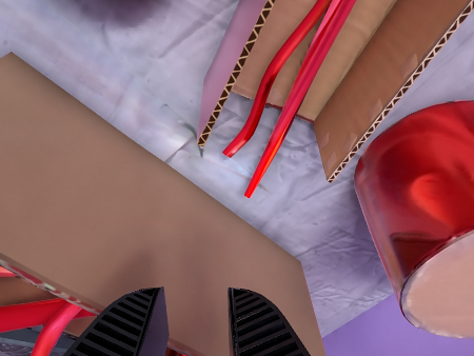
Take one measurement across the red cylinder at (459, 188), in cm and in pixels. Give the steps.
Real span ≈ 16.9 cm
Opposite edges: (459, 100), (459, 338)
Span in pixels = 338 - 100 = 238 px
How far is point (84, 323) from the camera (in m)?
0.413
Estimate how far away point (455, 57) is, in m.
0.248
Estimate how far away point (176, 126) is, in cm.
27.8
